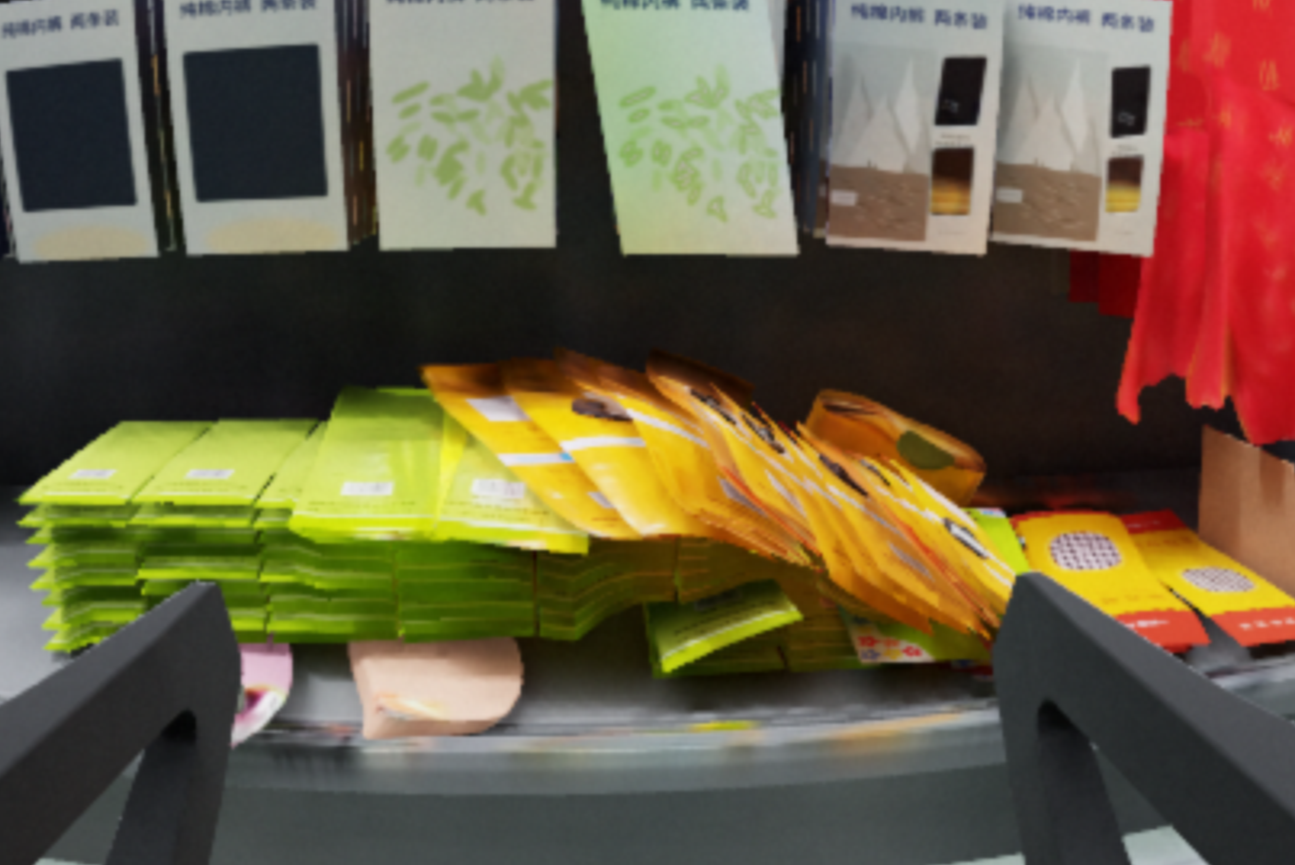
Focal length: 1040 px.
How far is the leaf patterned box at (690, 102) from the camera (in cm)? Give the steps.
Actual size ≈ 12.3 cm
Edge pixels: (600, 115), (776, 91)
Size in pixels = √((776 - 600)² + (115 - 91)²) = 178 px
Distance from the camera = focal length × actual size / size in pixels = 1040 × 12.3 / 178 = 71.9 cm
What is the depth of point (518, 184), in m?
0.715
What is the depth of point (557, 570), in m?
0.674
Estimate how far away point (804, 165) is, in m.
0.841
